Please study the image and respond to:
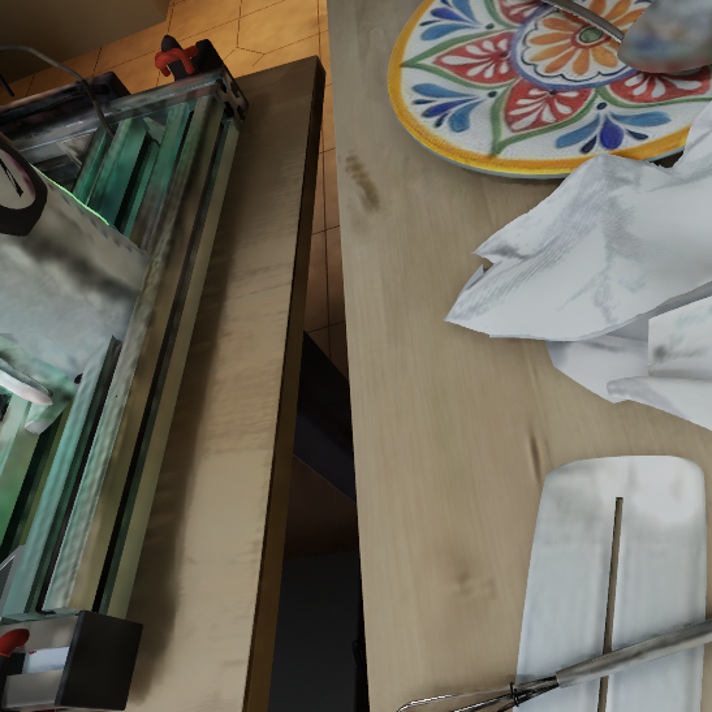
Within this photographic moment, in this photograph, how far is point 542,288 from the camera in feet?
0.869

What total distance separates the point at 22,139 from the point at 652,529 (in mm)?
668

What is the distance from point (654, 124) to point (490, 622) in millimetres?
261

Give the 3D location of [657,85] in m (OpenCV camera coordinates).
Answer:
(0.173, -0.154, 0.331)

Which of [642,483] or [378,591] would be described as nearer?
[642,483]

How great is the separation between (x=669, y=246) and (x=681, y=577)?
13.5 cm

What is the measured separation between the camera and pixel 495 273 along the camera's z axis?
0.985ft

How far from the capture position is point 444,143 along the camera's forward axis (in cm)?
36.1

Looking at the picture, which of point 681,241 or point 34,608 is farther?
point 34,608

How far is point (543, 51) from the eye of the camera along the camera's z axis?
1.282 feet

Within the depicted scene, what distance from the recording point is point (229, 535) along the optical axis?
1.216 ft

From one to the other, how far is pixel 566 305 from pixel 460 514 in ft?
0.329

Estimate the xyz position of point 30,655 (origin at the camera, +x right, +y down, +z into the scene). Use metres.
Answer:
(-0.156, 0.150, 0.331)

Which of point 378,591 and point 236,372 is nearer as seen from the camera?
point 378,591

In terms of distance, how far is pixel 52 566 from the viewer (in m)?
0.351

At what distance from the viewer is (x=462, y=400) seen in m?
0.284

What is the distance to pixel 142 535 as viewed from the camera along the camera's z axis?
37.8 centimetres
